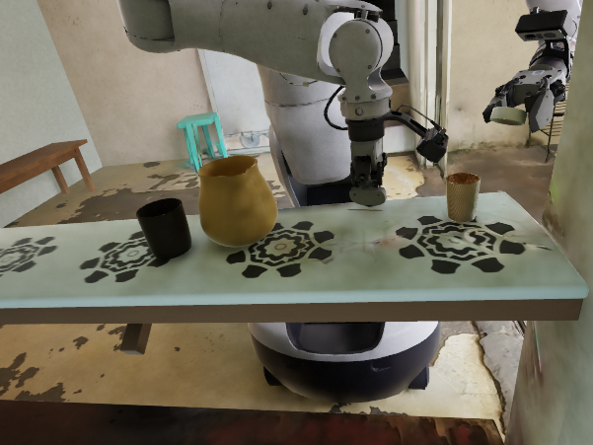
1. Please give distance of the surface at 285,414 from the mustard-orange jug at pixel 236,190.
62.2 centimetres.
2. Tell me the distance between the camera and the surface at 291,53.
52.8 centimetres.
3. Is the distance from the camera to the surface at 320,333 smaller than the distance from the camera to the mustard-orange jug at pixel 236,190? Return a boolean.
False
